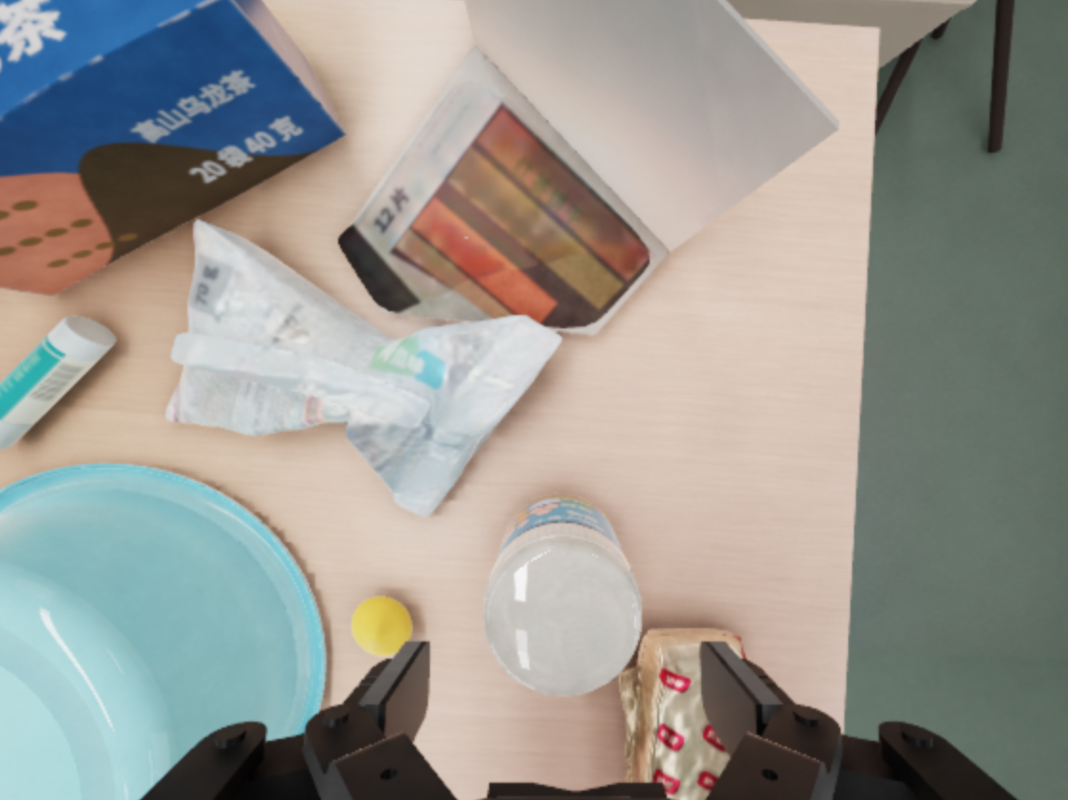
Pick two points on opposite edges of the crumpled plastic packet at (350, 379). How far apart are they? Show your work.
Actual span ≈ 16.5 cm
Edge pixels: (187, 332), (498, 423)
Apparent span = √((498 - 187)² + (423 - 332)²) = 324 px
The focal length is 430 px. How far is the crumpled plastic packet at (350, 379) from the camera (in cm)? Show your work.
Depth = focal length × actual span / apparent span = 430 × 16.5 / 324 = 21.9 cm
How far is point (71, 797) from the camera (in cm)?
17.8
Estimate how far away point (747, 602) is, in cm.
26.5
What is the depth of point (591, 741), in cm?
27.1
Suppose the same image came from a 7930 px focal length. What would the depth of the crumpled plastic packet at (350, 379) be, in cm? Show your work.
Depth = focal length × actual span / apparent span = 7930 × 16.5 / 324 = 403.8 cm
